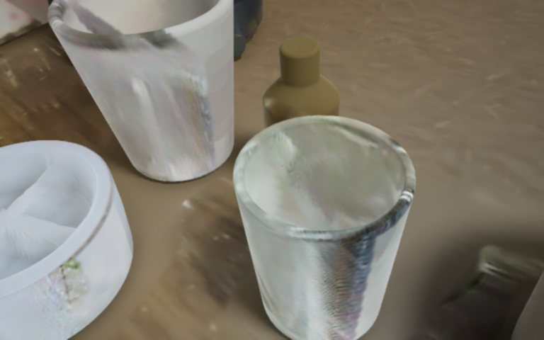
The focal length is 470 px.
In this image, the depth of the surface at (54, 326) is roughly 17.9 cm.
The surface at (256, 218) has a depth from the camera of 13.3 cm.
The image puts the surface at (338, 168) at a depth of 17.4 cm.
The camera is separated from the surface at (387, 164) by 15.5 cm.
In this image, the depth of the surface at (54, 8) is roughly 20.6 cm.
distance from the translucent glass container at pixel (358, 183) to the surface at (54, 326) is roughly 12.8 cm
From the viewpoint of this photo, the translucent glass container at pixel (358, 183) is 17.2 cm away.
